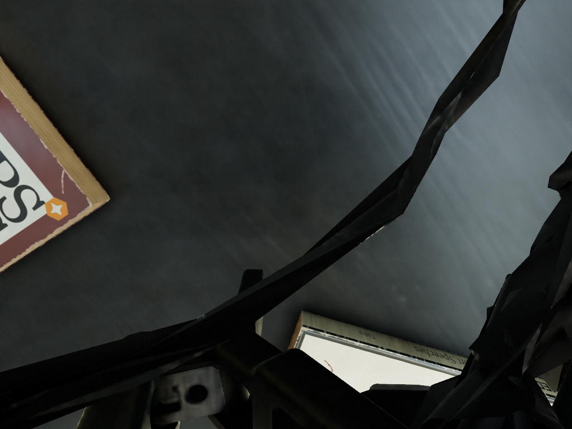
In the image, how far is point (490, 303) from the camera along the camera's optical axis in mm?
212

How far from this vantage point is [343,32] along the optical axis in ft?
0.57

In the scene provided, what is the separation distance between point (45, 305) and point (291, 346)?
12.7 cm

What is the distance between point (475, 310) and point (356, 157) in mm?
98

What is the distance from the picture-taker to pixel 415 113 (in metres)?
0.18

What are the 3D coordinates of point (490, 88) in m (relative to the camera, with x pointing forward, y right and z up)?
(0.180, 0.085, 0.052)

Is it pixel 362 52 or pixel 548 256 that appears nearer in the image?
pixel 548 256

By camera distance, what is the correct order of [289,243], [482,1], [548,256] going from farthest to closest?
[289,243]
[482,1]
[548,256]

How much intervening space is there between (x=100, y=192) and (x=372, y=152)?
123 mm

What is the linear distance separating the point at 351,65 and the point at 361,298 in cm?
10.9

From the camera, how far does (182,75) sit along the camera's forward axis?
0.598 feet

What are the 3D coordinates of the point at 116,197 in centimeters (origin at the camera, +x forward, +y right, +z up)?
(20.0, -7.8, 0.8)

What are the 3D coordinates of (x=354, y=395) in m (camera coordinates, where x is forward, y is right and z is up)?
(0.082, 0.013, -0.034)

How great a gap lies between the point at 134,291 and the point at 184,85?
0.10 meters

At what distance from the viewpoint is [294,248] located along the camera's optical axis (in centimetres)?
20.6

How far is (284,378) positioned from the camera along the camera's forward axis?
0.284ft

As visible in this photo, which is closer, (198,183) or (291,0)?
(291,0)

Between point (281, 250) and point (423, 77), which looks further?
point (281, 250)

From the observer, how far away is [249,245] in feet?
0.68

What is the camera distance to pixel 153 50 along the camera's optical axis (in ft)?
0.59

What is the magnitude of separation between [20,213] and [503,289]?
0.20m

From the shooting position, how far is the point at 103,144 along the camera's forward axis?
0.632ft

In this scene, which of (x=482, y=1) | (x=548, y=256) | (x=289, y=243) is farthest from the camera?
(x=289, y=243)
